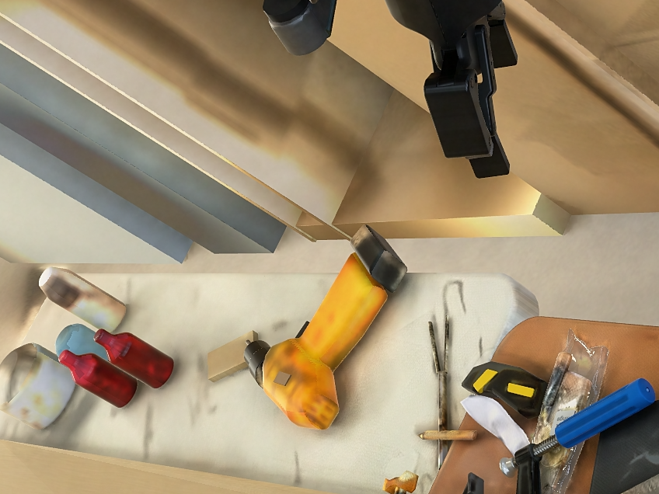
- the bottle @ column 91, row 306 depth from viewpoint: 2.42 m
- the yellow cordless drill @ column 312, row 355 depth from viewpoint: 1.90 m
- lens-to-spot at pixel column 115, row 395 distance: 2.28 m
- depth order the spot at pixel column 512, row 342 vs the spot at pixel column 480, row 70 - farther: the spot at pixel column 512, row 342
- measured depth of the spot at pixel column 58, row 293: 2.40 m
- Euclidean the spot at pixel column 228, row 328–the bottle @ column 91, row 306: 0.33 m
